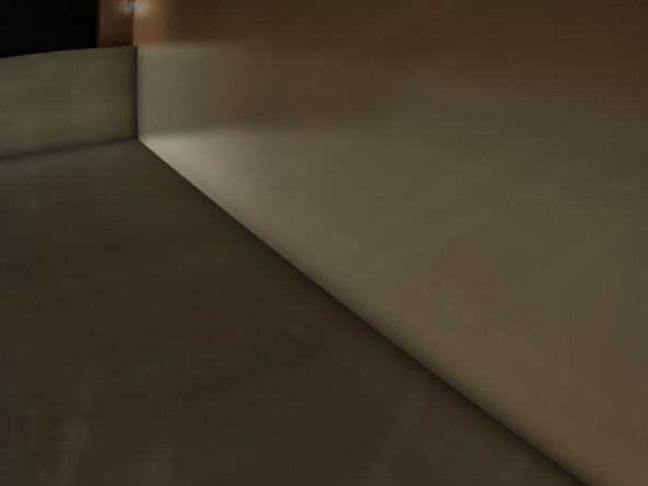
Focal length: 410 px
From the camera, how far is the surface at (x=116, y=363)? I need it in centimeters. Around 7.8 centimeters
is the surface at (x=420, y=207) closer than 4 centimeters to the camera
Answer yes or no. No
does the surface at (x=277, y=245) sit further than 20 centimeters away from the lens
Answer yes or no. No
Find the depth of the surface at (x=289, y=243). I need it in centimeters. Around 12.6 centimeters
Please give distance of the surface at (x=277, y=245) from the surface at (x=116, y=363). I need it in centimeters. Around 6.7 centimeters
